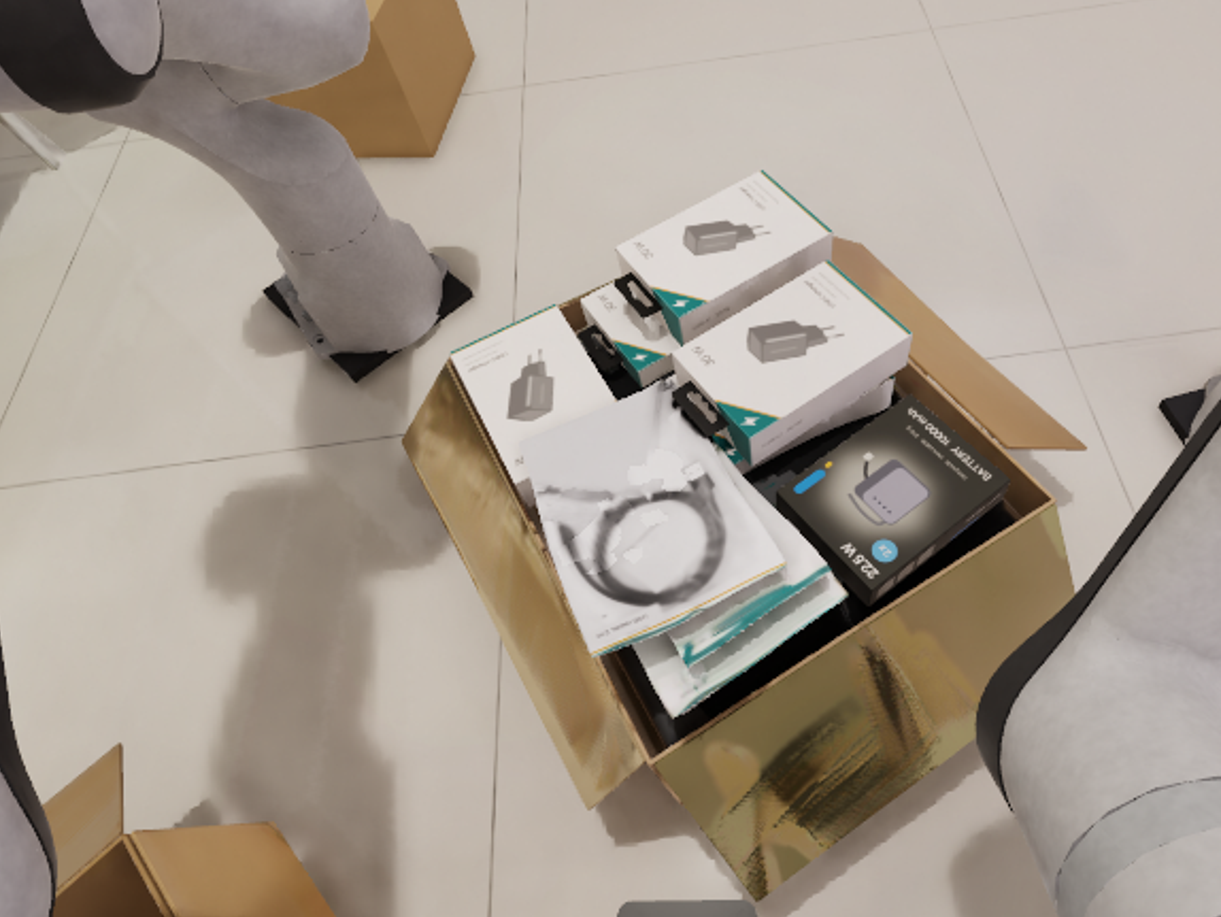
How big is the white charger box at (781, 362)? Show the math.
Actual size ≈ 16.7 cm
Edges: (693, 421), (876, 301)
Size in the image = √((876 − 693)² + (421 − 301)²) = 219 px
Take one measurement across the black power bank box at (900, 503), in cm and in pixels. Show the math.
Actual size ≈ 10.2 cm
Edges: (847, 438), (938, 550)
Size in the image = √((938 − 847)² + (550 − 438)²) = 144 px
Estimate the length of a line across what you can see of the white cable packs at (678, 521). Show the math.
Actual size ≈ 14.6 cm
Edges: (569, 601), (742, 476)
Size in the image = √((742 − 569)² + (601 − 476)²) = 213 px
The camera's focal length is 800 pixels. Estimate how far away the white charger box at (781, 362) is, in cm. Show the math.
Depth = focal length × actual size ÷ size in the image = 800 × 16.7 ÷ 219 = 61.0 cm
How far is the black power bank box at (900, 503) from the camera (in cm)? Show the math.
Depth = focal length × actual size ÷ size in the image = 800 × 10.2 ÷ 144 = 56.7 cm
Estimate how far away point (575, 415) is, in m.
0.616
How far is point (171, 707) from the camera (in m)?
0.725
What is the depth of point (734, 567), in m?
0.485
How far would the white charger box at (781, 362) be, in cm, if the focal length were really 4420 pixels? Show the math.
Depth = focal length × actual size ÷ size in the image = 4420 × 16.7 ÷ 219 = 337.1 cm
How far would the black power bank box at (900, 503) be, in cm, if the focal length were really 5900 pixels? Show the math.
Depth = focal length × actual size ÷ size in the image = 5900 × 10.2 ÷ 144 = 417.9 cm
